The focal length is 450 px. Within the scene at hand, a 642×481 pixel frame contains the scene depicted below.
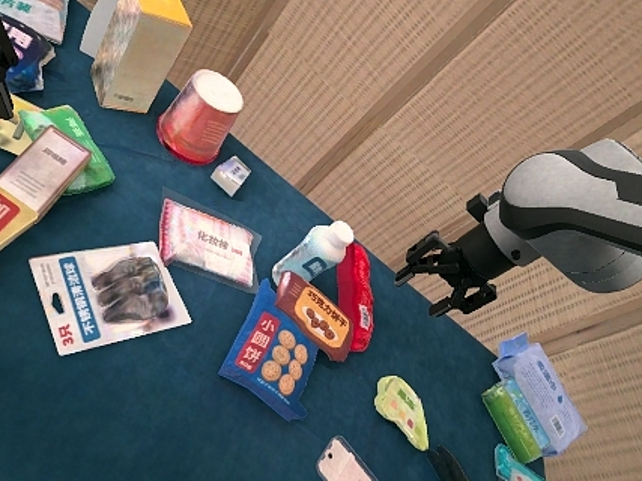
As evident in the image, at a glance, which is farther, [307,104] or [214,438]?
[307,104]

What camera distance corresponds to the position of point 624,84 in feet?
4.068

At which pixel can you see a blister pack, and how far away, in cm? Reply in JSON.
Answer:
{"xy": [112, 290], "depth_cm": 56.5}

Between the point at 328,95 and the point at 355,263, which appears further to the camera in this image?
the point at 328,95

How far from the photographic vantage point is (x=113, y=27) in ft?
2.200

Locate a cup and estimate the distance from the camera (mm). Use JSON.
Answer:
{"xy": [187, 128], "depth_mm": 730}

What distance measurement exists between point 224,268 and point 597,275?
1.605 ft

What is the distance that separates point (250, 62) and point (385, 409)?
1.387m

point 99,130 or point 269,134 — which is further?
point 269,134

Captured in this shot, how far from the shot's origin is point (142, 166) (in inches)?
28.06

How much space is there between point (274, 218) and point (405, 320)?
34.5 centimetres

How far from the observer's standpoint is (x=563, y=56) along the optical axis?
1270 mm

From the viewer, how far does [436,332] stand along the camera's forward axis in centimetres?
98.1

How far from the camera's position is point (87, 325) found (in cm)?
53.9

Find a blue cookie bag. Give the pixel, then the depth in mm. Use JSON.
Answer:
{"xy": [271, 369], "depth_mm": 628}

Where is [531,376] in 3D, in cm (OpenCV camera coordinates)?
(47.1, 30.4, 101.2)

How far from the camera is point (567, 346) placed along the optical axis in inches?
61.74

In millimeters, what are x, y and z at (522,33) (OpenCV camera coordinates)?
(572, -588, 1286)

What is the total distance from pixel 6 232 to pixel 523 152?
4.565 ft

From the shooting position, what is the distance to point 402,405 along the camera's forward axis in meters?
0.770
